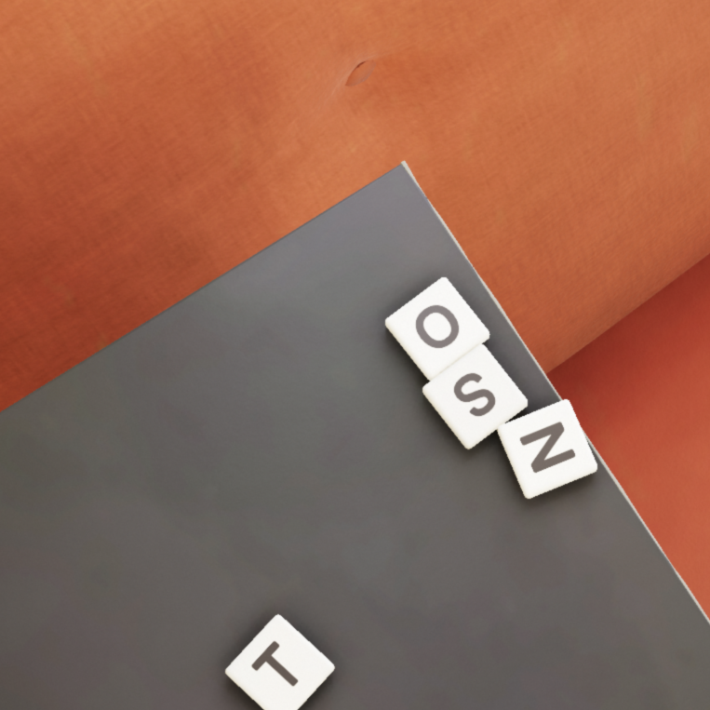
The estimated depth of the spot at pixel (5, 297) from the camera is 76.0 cm.
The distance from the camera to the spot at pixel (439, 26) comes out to 78.2 cm.
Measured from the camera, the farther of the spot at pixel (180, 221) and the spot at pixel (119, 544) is the spot at pixel (180, 221).
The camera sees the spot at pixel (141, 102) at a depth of 72.7 cm.
